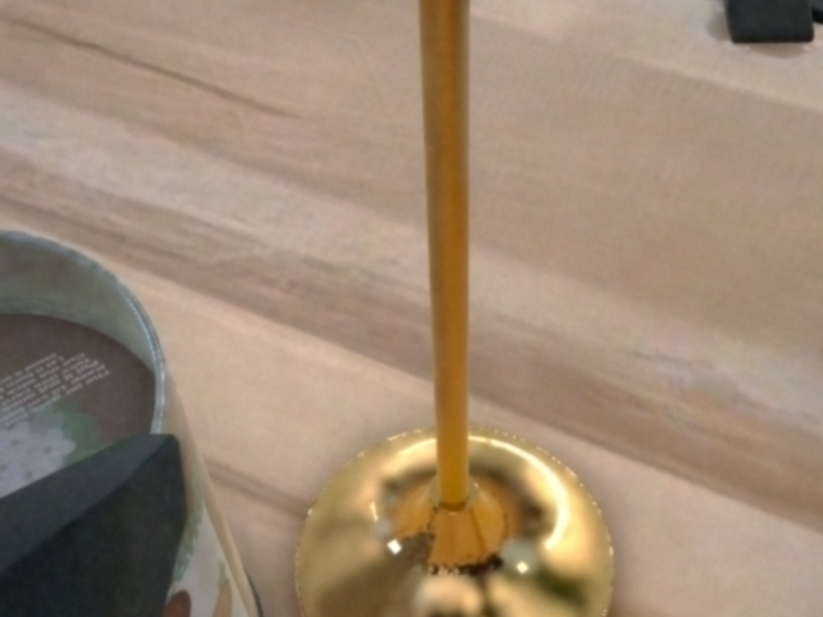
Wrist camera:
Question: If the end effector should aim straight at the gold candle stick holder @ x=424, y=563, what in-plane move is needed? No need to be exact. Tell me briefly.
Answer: I'd say 0.02 meters to the left and 0.06 meters down.

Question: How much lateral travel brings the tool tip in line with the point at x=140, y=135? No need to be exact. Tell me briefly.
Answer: My estimate is 0.11 meters to the left.

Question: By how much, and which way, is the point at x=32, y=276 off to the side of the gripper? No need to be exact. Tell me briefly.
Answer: I'd say 0.08 meters to the left.

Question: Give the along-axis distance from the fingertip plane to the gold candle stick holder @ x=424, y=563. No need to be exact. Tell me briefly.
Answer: About 0.08 meters, forward only.

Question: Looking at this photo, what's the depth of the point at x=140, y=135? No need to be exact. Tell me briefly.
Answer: 0.32 meters from the camera.

